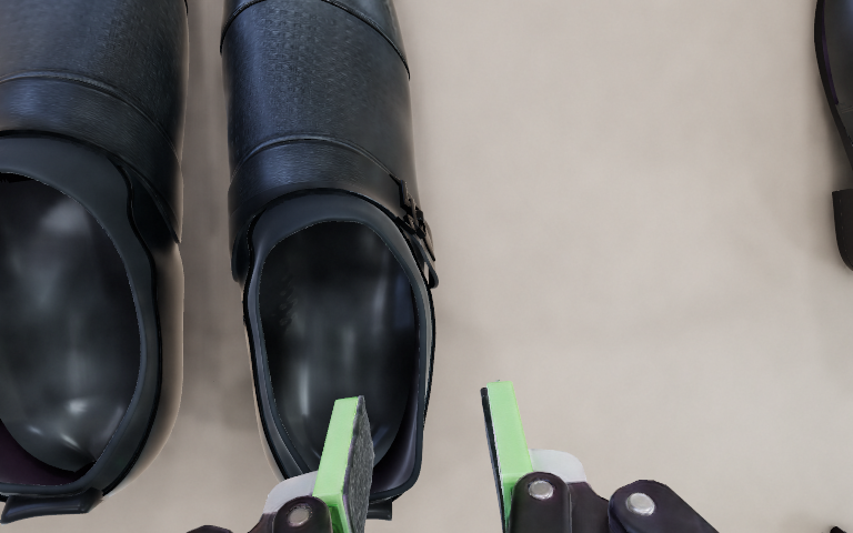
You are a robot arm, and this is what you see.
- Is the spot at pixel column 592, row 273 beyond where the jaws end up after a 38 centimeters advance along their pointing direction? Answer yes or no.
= no
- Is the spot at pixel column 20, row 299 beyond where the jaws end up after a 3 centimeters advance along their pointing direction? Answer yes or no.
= yes
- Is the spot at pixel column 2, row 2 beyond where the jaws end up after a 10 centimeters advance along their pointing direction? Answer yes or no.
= no
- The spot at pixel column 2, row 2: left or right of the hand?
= left
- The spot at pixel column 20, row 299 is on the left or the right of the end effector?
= left
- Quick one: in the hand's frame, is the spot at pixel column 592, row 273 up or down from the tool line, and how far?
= 2.3 centimeters down
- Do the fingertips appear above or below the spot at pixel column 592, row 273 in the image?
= below
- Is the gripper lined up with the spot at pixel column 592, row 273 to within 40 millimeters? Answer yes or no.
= no
